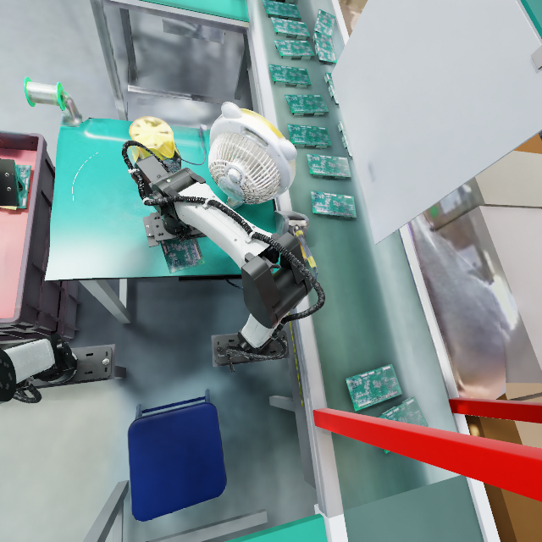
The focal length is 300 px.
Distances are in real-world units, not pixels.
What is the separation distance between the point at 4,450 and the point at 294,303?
1.433m

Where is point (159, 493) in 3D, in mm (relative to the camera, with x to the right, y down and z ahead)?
(-331, 660, 899)

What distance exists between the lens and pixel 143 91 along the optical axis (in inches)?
70.09

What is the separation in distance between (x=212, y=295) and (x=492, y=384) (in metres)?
1.211

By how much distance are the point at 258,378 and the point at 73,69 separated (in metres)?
2.100

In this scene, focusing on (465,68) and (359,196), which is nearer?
(465,68)

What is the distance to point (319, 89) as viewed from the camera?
1.245 meters

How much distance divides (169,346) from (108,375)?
0.781m

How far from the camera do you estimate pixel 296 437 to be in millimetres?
1482

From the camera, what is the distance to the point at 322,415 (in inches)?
29.38

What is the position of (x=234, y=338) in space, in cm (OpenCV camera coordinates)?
(-9.8, 17.8, 80.2)

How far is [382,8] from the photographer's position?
550 mm

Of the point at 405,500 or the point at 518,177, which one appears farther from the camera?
the point at 518,177

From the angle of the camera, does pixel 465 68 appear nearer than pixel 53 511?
Yes

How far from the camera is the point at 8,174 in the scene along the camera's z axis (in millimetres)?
440

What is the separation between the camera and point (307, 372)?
2.724 feet

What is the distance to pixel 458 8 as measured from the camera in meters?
0.406
